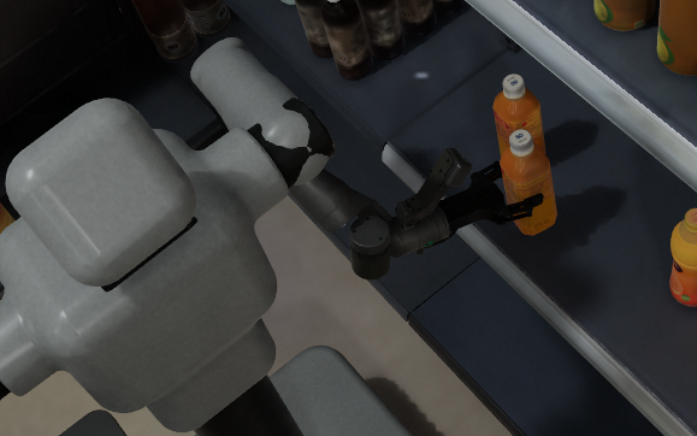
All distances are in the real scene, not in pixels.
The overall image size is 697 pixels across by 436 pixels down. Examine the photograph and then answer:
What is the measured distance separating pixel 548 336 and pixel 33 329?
1396 millimetres

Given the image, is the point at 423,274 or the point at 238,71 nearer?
the point at 238,71

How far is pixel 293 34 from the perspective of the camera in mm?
2288

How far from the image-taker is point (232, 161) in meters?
1.380

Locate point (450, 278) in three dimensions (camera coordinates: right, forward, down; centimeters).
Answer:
(21.4, 262.4, 12.7)

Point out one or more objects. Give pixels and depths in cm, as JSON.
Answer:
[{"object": "yellow capped orange juice bottle", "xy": [686, 269], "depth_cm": 175.5}, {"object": "dark bottle", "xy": [347, 46], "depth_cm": 212.0}, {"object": "white capped juice bottle", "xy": [529, 177], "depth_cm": 179.4}]

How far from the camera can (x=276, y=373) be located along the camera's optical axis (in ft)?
7.897

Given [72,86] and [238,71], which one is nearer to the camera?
[238,71]

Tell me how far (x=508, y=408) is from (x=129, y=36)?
129.2cm

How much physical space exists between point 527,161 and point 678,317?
32.6 cm

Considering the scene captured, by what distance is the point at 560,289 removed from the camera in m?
1.906

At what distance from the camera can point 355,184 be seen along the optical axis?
9.149 ft

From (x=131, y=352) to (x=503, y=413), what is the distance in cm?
123.3

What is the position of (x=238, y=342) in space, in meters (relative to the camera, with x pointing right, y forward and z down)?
(-0.134, 1.520, 0.152)

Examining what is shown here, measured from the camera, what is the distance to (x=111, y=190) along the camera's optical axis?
115.7cm

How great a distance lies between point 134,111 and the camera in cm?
118.1

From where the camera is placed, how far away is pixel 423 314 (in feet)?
8.488

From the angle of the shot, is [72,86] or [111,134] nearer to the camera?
[111,134]
